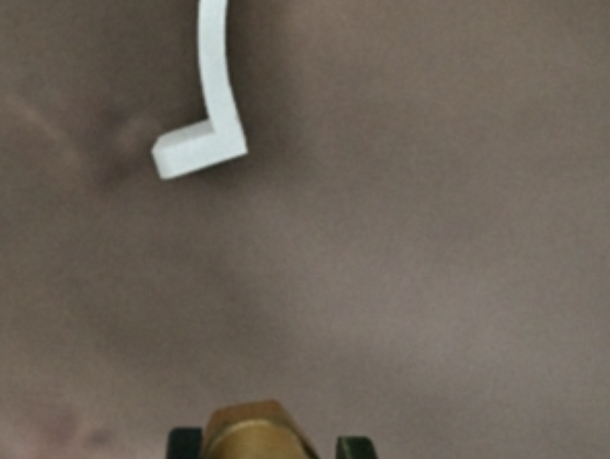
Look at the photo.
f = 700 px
Operator: depth check: point (x=209, y=72) vs point (x=306, y=132), which is farther
Robot: point (x=306, y=132)
Operator: Looking at this photo, what's the depth of point (x=185, y=113) in millimetres?
Robot: 206
Operator: Compute the depth of point (x=256, y=82) in camera coordinates. Measure in millimetres.
Robot: 206
Operator: What distance separates point (x=383, y=437) from the camera in millimetres?
Robot: 247
Operator: distance camera point (x=588, y=99)
Measure in millimetres.
Robot: 220
Operator: Find the distance between point (x=383, y=437) and point (x=336, y=5). Measure in millimetres.
Robot: 142
